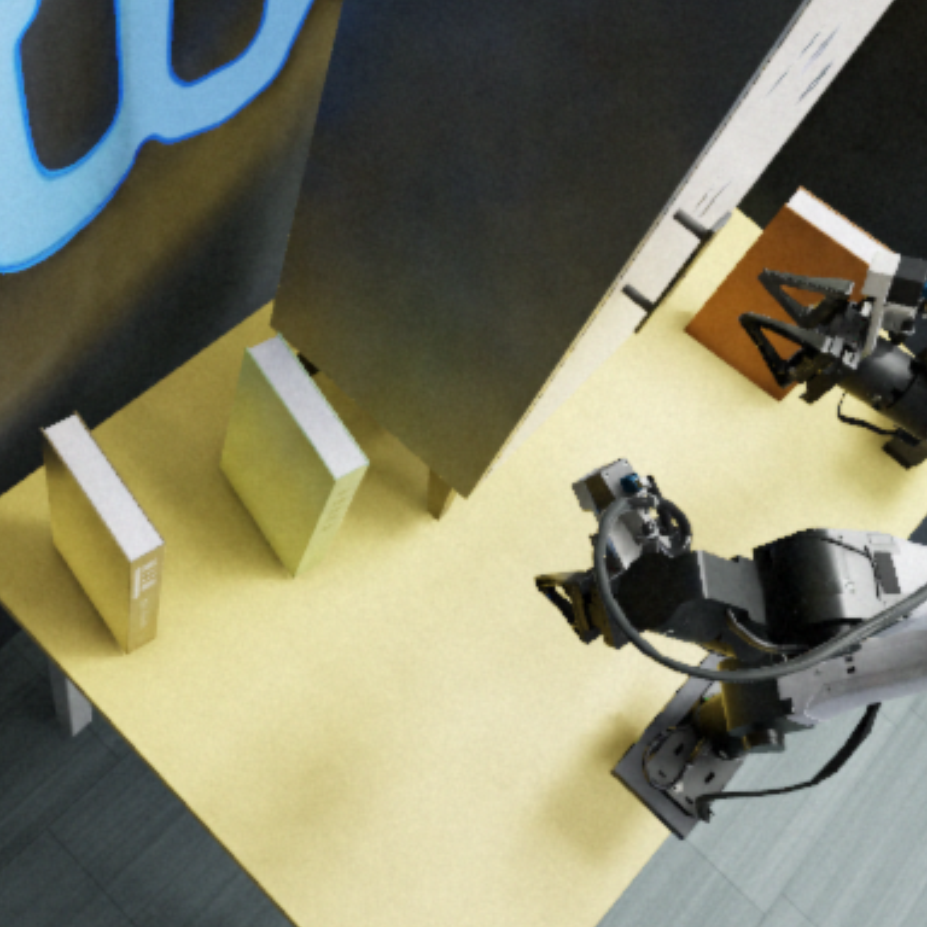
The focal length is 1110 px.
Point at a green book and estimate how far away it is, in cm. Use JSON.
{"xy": [317, 474], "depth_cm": 110.5}
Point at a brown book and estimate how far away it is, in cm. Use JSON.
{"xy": [80, 503], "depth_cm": 105.7}
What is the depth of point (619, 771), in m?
1.12
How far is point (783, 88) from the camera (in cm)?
84.2
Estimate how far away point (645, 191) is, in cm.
81.6
